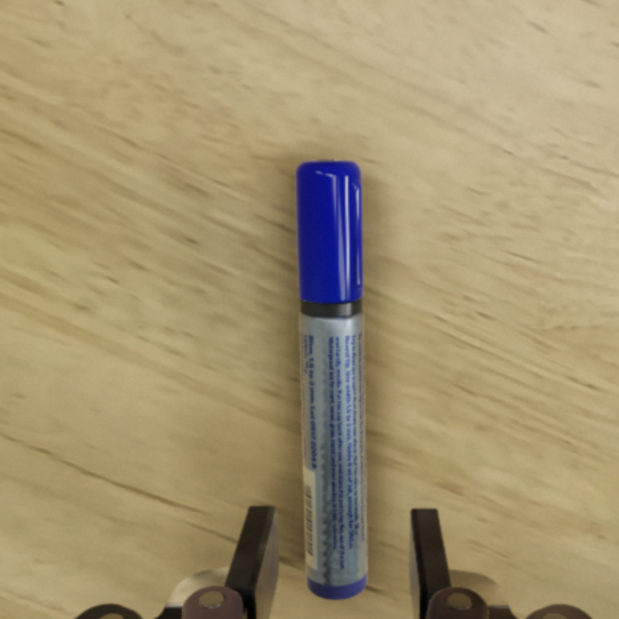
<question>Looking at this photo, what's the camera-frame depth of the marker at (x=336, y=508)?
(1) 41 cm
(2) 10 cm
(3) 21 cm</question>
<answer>3</answer>
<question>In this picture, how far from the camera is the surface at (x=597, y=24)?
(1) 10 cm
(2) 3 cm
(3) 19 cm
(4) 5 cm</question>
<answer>3</answer>
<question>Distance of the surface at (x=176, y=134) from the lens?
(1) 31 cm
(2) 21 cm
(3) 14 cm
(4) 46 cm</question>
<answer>2</answer>
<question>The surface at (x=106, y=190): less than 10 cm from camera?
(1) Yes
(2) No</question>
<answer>2</answer>
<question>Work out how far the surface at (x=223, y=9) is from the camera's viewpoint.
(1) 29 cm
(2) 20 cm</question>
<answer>2</answer>
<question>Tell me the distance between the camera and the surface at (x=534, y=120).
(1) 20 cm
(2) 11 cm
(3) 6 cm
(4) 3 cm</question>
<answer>1</answer>
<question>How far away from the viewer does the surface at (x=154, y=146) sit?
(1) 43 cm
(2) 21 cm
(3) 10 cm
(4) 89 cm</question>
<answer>2</answer>
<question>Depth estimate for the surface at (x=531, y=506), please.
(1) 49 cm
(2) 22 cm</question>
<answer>2</answer>
